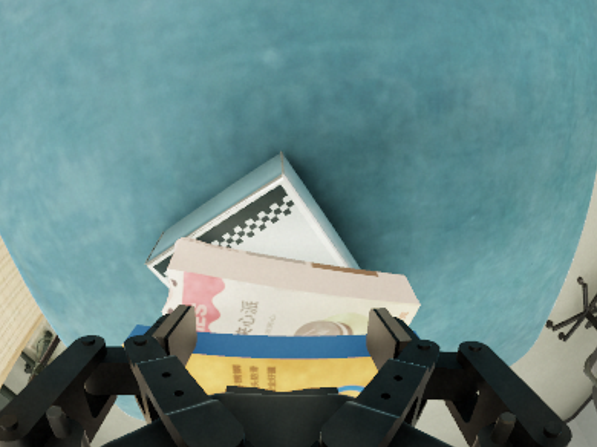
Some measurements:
Question: Fingertips: closer than 6 inches to the white box at (277,216)?
a. Yes
b. No
Answer: a

